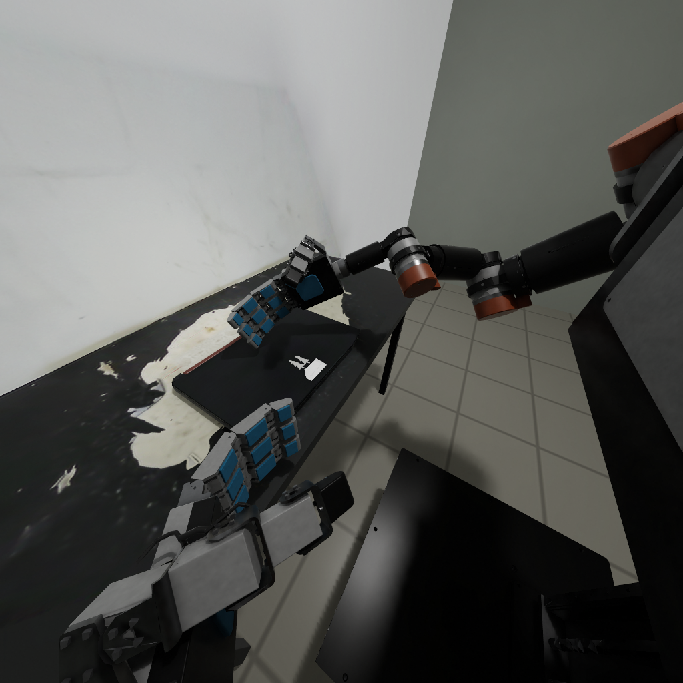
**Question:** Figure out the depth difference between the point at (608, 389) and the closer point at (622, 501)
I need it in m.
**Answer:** approximately 0.05 meters

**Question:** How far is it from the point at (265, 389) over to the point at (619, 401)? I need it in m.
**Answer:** approximately 0.49 meters

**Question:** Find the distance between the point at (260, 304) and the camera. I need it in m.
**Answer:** approximately 0.56 meters

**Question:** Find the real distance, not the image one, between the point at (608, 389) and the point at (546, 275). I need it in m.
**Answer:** approximately 0.39 meters

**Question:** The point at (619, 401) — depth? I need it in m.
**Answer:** approximately 0.18 meters

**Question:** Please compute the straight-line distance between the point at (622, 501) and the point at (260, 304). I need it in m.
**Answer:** approximately 0.58 meters

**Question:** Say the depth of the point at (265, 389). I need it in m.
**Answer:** approximately 0.49 meters

